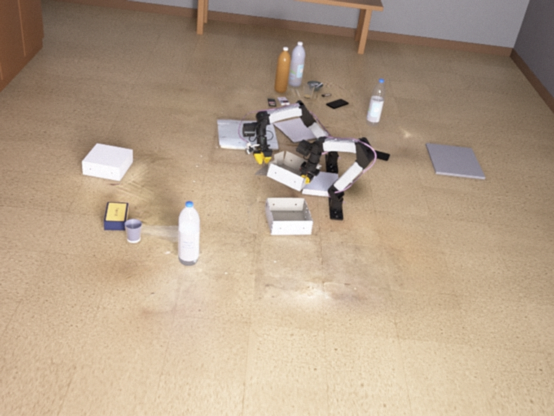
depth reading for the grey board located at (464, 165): 3.8 meters
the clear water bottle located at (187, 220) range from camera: 2.6 meters
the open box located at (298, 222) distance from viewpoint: 3.0 meters
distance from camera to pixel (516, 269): 3.1 meters
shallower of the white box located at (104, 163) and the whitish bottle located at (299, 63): the white box
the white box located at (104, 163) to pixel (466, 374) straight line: 2.0 meters
